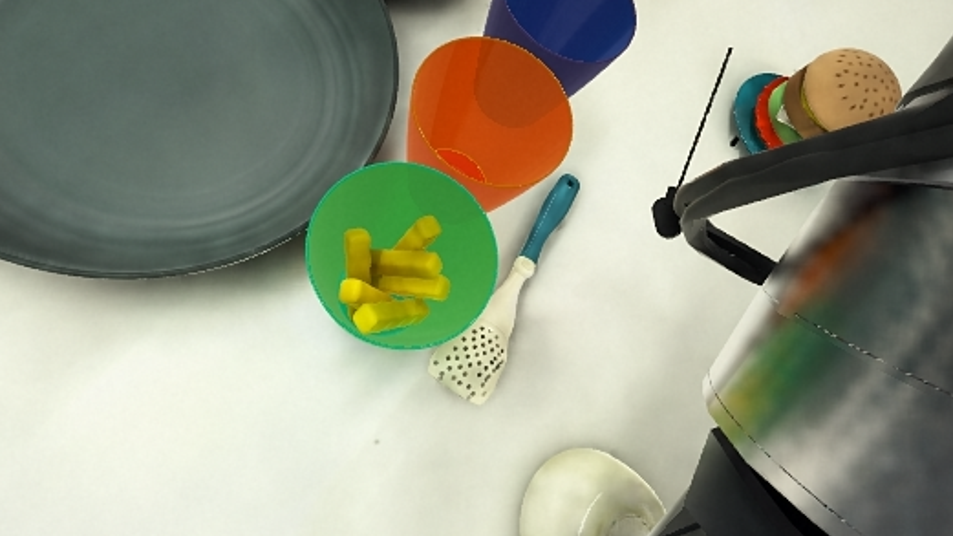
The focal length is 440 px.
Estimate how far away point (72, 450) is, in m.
0.198
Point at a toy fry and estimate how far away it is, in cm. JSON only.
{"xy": [443, 289], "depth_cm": 21.1}
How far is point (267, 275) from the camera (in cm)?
23.6
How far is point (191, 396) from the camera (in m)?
0.214
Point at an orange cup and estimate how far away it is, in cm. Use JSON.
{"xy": [520, 132], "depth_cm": 24.1}
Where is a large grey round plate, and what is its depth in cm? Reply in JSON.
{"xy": [262, 39], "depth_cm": 26.0}
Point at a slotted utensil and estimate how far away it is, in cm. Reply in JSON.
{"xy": [500, 313], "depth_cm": 25.0}
